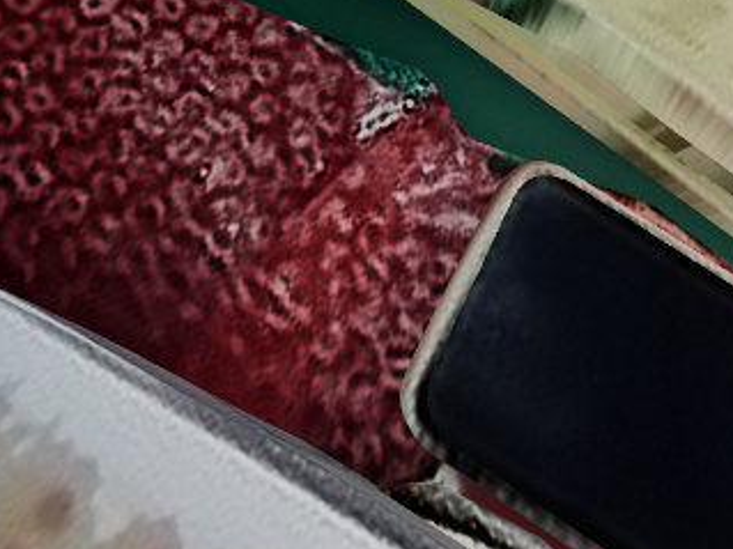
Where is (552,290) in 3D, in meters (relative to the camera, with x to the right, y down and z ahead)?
(0.047, 0.002, 0.124)

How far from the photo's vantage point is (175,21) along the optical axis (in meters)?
0.14

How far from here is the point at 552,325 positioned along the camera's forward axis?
0.404 feet

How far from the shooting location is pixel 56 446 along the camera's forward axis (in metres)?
0.12

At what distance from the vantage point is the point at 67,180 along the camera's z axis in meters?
0.14

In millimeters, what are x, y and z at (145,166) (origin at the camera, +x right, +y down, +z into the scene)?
(-59, -31, 136)

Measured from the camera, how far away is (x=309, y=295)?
136mm

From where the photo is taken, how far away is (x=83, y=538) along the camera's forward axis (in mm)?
113

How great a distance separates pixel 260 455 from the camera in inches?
4.76

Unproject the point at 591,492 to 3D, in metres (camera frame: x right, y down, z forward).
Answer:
(0.054, 0.049, 0.122)

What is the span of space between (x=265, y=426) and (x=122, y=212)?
2.63 inches

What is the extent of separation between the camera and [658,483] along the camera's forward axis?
12.3cm

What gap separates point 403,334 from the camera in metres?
0.14
